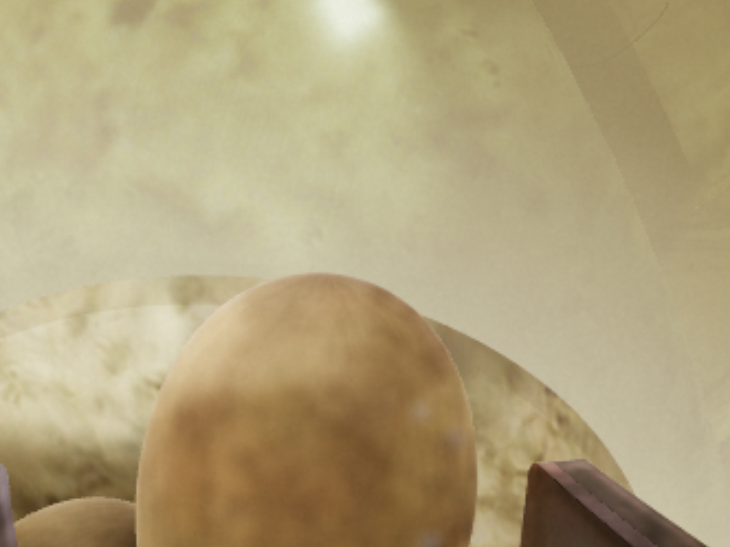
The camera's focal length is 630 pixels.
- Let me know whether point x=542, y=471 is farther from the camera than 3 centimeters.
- yes
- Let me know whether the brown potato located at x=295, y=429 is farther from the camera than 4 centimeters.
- yes
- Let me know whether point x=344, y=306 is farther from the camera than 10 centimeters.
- no
